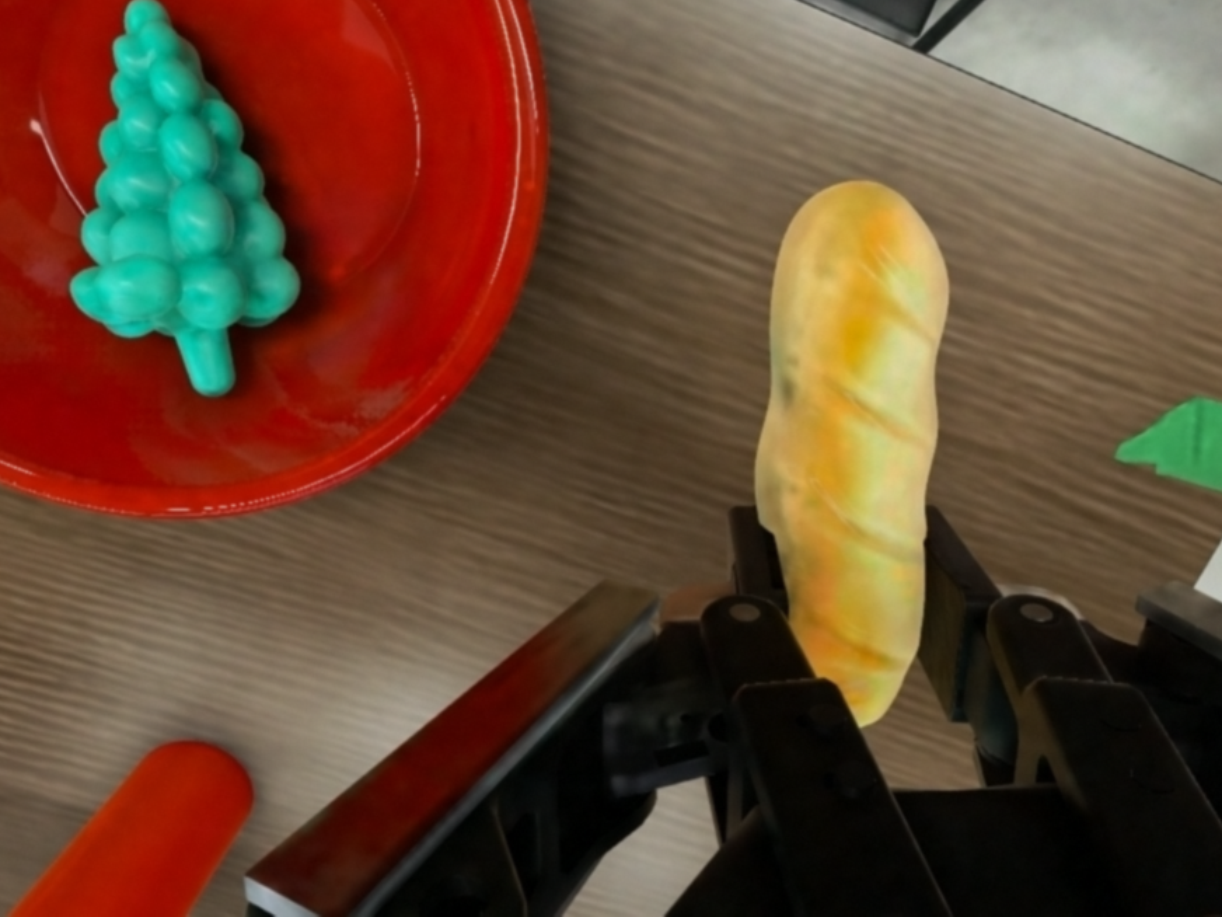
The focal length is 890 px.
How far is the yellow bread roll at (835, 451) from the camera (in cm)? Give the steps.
Actual size: about 2.9 cm
Endpoints: (758, 445), (931, 459)
Apparent size = sqrt((931 - 758)^2 + (459 - 445)^2) = 174 px
Distance from the camera = focal length * actual size / apparent size = 890 * 2.9 / 174 = 14.8 cm
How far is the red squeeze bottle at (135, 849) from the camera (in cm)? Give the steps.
Actual size: about 3.5 cm
Endpoints: (94, 814), (195, 901)
Apparent size = sqrt((195 - 94)^2 + (901 - 814)^2) = 133 px
Distance from the camera = focal length * actual size / apparent size = 890 * 3.5 / 133 = 23.4 cm
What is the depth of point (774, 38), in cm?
21.4
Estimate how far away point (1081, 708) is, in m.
0.096
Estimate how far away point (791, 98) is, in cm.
21.7
